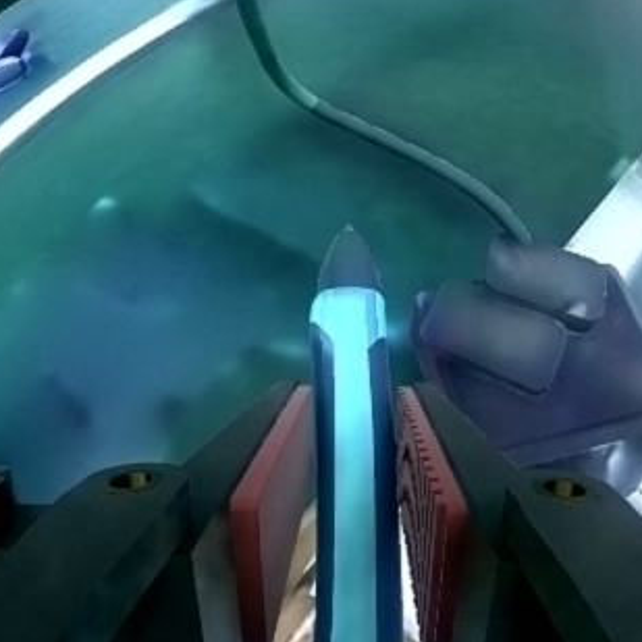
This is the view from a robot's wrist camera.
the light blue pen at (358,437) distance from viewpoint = 11.7 cm
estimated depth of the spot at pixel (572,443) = 21.4 cm
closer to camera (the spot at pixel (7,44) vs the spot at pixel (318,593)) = the spot at pixel (318,593)
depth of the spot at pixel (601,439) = 22.0 cm
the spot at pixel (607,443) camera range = 23.0 cm
